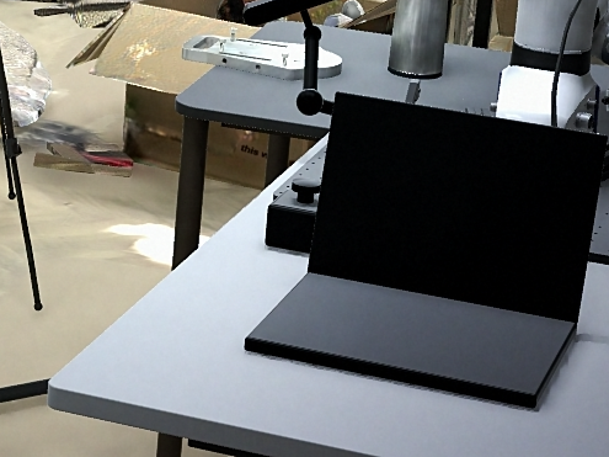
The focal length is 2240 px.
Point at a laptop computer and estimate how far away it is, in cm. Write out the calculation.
Position in the image: (470, 301)
Edges: (315, 220), (585, 275)
Size in the image = √((585 − 315)² + (275 − 220)²) = 276 px
Physical size ≈ 33.9 cm
Distance = focal length × physical size ÷ size in the image = 2240 × 33.9 ÷ 276 = 275.1 cm
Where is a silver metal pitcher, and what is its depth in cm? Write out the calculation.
Position in the image: (409, 38)
Edges: (395, 13), (446, 18)
Size in the image = √((446 − 395)² + (18 − 13)²) = 51 px
Physical size ≈ 9.0 cm
Distance = focal length × physical size ÷ size in the image = 2240 × 9.0 ÷ 51 = 395.3 cm
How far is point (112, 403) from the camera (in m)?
2.409
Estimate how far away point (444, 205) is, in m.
2.730
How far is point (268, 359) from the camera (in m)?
2.548
